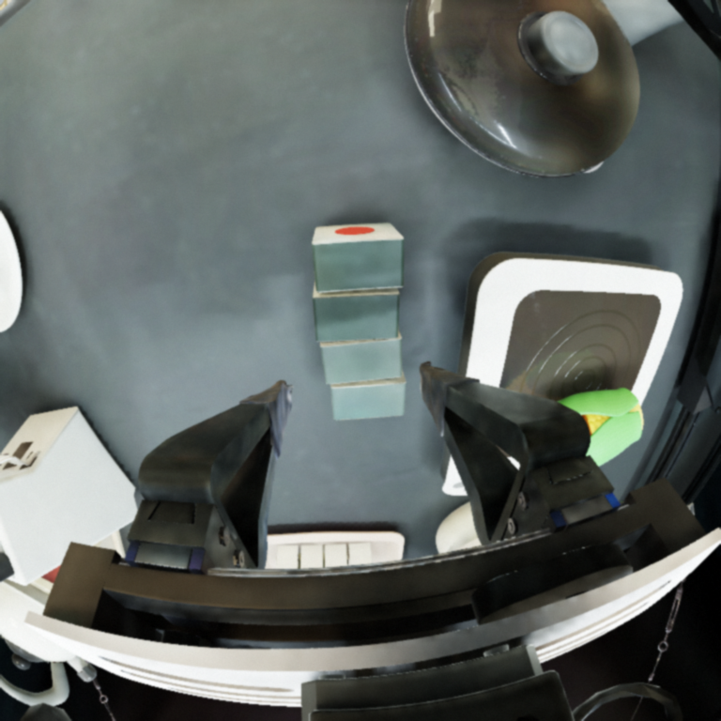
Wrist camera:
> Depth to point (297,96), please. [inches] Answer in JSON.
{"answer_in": 5}
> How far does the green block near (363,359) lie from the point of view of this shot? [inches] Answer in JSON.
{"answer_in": 6}
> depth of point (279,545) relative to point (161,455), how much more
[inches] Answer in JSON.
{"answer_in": 9}
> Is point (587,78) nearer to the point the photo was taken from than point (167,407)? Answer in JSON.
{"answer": true}
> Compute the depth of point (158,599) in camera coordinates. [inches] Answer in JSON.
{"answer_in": 2}
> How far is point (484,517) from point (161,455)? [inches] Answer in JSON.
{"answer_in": 4}
